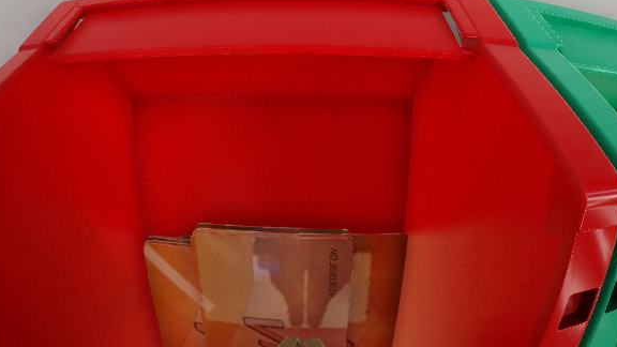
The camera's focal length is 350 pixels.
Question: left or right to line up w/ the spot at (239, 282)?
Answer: Left

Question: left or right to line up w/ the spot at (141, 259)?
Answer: Left

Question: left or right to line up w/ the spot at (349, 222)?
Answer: Right

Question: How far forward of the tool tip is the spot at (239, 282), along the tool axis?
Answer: 0.014 m

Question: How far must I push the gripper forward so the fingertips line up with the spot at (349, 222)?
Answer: 0.027 m

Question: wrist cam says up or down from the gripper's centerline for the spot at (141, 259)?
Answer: Up

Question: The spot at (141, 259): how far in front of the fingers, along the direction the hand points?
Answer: 0.020 m

